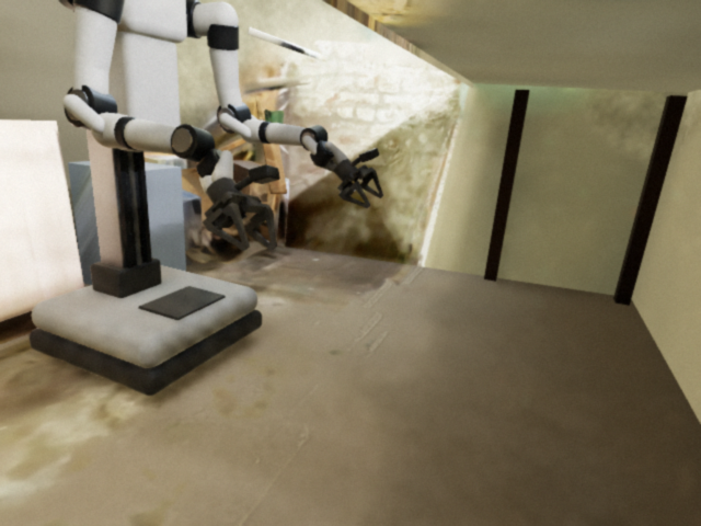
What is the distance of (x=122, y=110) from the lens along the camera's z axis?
1.127 m

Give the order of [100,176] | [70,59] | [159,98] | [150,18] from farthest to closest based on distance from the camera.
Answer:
[70,59], [100,176], [159,98], [150,18]

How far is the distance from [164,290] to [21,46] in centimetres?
137.0

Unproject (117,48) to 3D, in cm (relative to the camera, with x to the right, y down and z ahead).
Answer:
(-56.4, -51.8, 108.2)

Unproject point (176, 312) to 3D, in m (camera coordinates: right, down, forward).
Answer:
(-0.484, 0.139, 1.245)

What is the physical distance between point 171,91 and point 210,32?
0.653ft

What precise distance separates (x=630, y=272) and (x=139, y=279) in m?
2.036

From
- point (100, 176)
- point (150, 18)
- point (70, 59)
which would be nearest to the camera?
point (150, 18)

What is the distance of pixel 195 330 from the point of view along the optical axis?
48.60 inches

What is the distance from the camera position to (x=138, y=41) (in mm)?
1092

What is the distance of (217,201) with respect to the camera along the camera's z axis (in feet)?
2.571

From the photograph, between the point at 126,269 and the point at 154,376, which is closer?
the point at 154,376

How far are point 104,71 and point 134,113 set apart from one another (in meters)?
0.183

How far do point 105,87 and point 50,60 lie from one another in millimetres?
1442

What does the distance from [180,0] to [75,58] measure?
36.3cm

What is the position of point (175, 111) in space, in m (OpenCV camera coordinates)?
(-0.483, -0.419, 1.235)

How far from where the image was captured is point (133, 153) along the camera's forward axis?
128.7 cm

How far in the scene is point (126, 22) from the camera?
1.040 m

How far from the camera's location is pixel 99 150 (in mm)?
1246

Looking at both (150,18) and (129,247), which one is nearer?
(150,18)

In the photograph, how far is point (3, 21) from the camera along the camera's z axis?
71.25 inches

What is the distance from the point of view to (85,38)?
0.908 m

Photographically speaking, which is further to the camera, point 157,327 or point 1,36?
point 1,36
